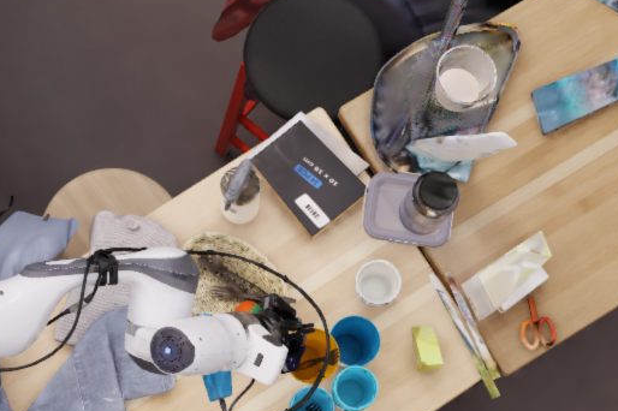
how far away is the blue rectangular slab at <569, 95> from the black box at <307, 162> Answer: 1.7 ft
From this photo, how wide is the black box at <307, 162>? Answer: 0.6 ft
Camera-to-black box at <307, 162> range? Answer: 9.4 ft
